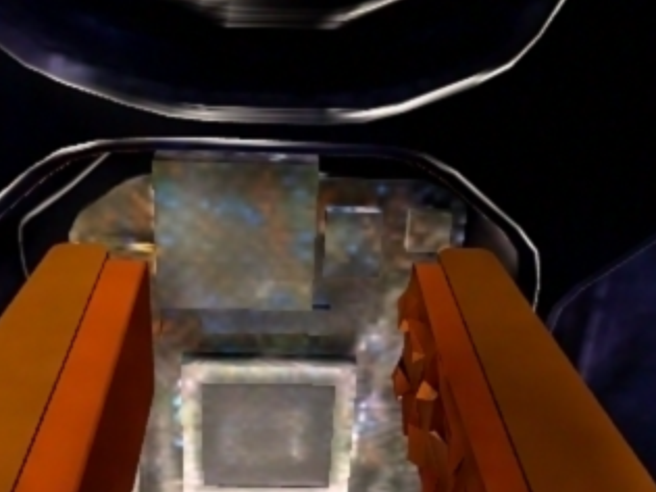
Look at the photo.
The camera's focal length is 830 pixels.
Based on this photo, what's the distance between point <604, 307> and point <563, 238>?
a) 27 mm
b) 45 mm
Answer:
a
Depth to point <644, 320>, please.
a) 194 mm
b) 419 mm
c) 42 mm
d) 90 mm
Answer:
d
Point <604, 307>: less than 40 mm from camera?
a) Yes
b) No
Answer:
b
Compare the depth of point <146, 224> and point <571, 403>. Which is farther?
a) point <146, 224>
b) point <571, 403>
Answer:
a
What depth would a depth sensor at the camera report for point <294, 401>?
a) 87 mm
b) 140 mm
c) 54 mm
Answer:
a
Check whether the distance from the camera to point <563, 238> exceeds 200 mm.
a) No
b) Yes
Answer:
a
does the camera sit more than 50 mm from point <650, 186>
a) Yes
b) No
Answer:
a
